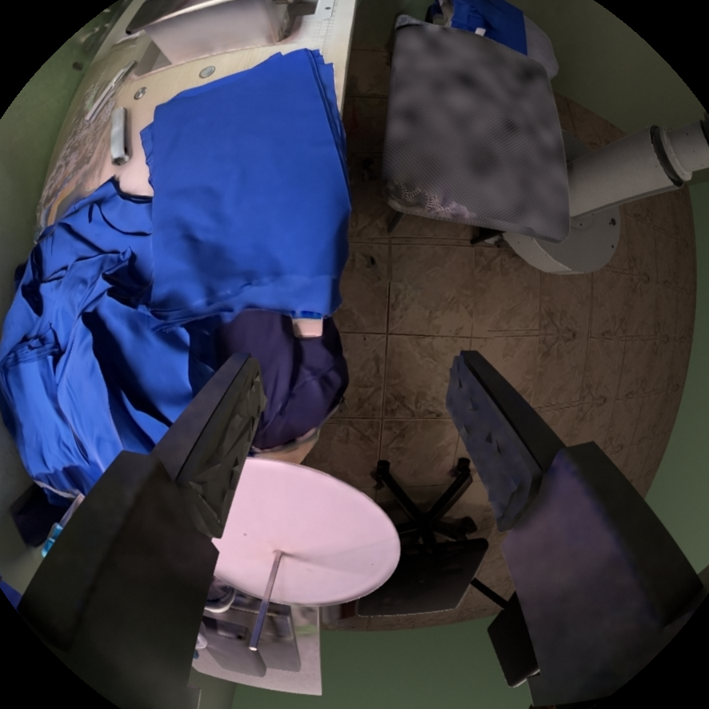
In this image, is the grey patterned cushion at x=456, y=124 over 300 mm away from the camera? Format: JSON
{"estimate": true}
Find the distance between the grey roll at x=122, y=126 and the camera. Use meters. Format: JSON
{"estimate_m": 0.226}
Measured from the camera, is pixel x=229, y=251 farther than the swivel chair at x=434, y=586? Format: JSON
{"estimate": false}
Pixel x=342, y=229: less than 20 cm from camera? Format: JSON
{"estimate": false}
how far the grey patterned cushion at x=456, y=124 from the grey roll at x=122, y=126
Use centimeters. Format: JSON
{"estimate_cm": 57.4}
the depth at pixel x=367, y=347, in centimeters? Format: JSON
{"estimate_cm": 110.3}
